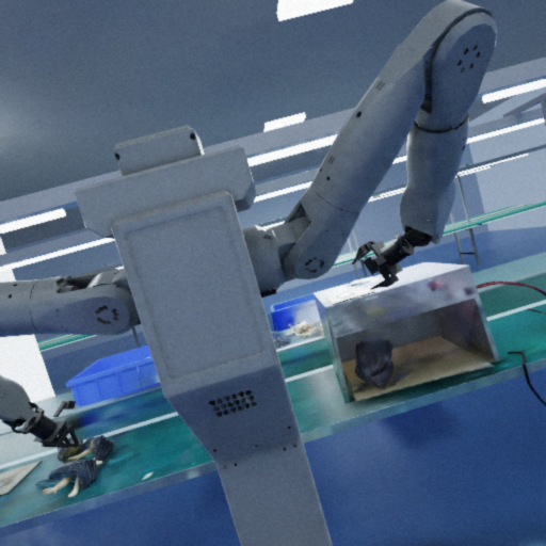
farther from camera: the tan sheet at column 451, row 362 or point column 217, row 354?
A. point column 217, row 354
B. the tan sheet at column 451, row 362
B

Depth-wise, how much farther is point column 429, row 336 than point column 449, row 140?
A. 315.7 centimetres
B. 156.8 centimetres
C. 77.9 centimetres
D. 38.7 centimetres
C

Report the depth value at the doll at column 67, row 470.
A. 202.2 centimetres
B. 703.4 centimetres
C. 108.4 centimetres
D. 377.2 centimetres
C

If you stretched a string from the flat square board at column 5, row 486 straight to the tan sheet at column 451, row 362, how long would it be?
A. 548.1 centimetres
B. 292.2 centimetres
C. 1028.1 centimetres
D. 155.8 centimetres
D

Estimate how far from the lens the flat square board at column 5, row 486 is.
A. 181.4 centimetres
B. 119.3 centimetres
B

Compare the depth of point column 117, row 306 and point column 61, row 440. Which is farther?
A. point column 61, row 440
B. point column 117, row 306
A

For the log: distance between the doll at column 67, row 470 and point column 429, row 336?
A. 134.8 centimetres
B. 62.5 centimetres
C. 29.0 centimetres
A

